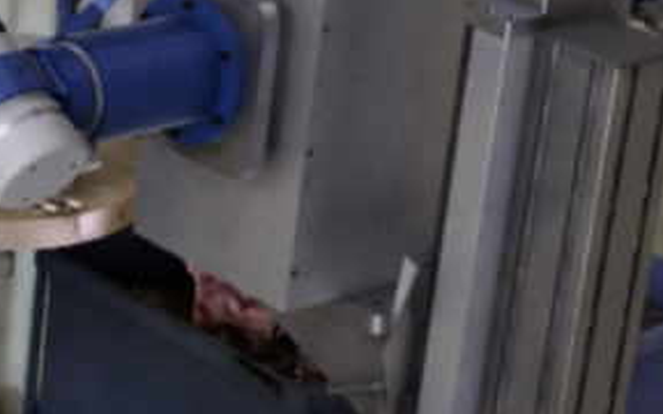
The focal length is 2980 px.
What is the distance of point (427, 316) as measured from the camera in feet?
7.405

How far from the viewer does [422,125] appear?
7.572ft

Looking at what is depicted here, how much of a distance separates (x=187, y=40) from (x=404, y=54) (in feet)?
0.584

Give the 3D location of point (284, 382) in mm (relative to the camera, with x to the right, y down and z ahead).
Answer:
(-46, 170, 2888)

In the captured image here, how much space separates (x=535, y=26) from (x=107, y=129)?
0.320m

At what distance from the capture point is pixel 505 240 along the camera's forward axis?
2230 mm

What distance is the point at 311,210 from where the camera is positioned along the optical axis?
2.249 metres

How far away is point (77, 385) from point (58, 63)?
1.066 meters

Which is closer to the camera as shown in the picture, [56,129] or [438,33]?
[56,129]

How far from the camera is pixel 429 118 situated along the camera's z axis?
7.582 ft

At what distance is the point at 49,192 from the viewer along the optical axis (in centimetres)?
210.6

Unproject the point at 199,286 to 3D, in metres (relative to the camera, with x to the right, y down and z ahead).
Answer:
(-0.137, 0.082, 3.085)

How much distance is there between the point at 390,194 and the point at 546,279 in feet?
0.543

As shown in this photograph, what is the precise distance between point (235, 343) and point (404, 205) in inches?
30.01

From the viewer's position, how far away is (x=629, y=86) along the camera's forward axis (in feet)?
7.063

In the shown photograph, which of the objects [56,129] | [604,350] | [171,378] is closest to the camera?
[56,129]

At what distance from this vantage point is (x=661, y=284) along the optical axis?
11.431 feet

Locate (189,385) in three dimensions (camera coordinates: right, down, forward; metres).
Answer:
(-0.143, 0.180, 3.001)

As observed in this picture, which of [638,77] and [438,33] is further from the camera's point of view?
[438,33]

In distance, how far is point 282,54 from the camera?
221.8 cm

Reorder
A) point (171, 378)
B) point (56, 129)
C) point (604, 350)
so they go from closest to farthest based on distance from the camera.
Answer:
point (56, 129) → point (604, 350) → point (171, 378)

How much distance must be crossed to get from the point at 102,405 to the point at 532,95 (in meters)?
1.044
